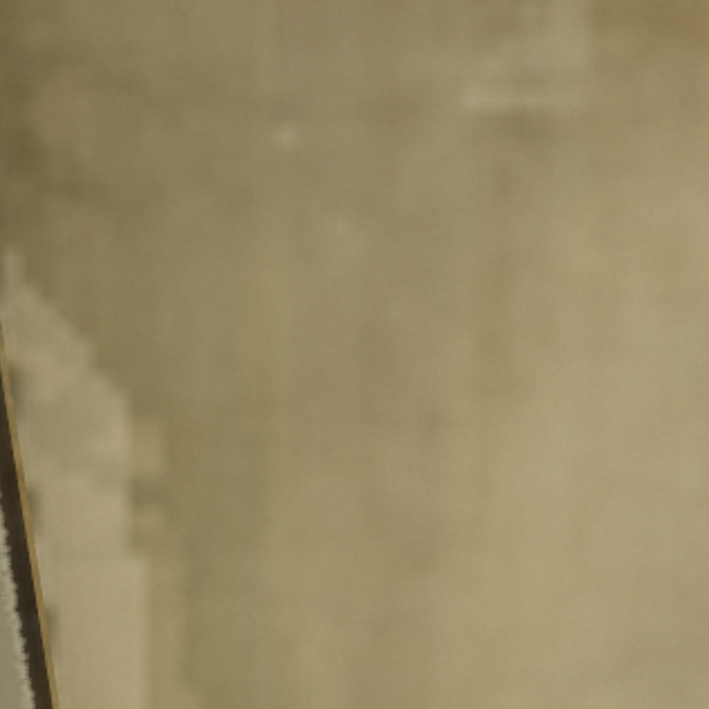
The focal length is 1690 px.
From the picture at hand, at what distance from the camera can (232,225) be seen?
354mm

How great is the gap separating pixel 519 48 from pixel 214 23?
61 mm

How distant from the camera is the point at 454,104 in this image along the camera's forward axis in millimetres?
342

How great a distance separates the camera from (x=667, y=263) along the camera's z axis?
367mm

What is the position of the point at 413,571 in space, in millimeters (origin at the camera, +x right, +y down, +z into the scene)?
(14, 52, 411)

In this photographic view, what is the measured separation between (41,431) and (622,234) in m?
0.14

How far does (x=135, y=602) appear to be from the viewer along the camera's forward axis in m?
0.41

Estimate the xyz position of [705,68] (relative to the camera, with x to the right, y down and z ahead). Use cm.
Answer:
(7.1, -5.8, 34.2)

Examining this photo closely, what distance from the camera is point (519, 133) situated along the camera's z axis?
34.7 cm

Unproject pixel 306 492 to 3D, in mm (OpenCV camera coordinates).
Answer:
(-11, 32, 395)

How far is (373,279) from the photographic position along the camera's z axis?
36.4cm

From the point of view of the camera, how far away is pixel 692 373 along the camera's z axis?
1.262ft

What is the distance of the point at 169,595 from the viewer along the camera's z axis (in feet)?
1.34

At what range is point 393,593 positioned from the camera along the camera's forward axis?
0.41 metres
